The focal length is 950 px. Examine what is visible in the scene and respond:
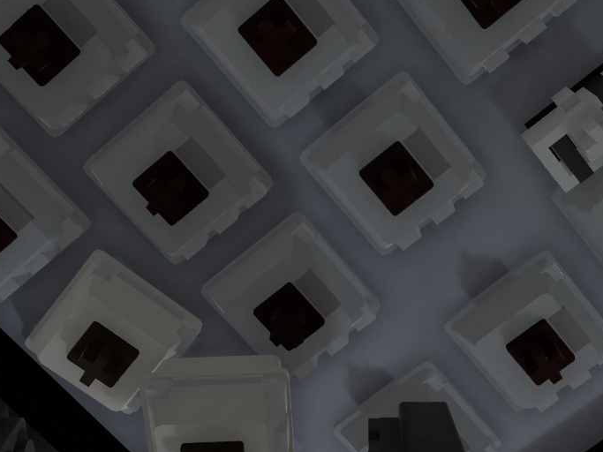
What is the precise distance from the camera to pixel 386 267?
0.110 meters

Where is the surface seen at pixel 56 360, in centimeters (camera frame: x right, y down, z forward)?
(-2.7, 1.5, 10.8)

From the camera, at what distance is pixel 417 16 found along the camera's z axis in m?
0.100

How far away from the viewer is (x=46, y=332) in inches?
4.33

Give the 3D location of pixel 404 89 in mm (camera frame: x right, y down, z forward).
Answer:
(11, -14, 101)

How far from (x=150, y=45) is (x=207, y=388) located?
0.036 m

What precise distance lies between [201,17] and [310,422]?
0.165ft

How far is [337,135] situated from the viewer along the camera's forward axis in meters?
0.103

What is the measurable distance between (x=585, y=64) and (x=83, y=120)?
55mm

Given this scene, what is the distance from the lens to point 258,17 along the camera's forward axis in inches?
3.74

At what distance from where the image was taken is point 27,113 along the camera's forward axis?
106 millimetres

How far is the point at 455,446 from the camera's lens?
0.084 metres

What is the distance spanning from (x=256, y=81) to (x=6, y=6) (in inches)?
1.00

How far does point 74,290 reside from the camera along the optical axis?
110 millimetres
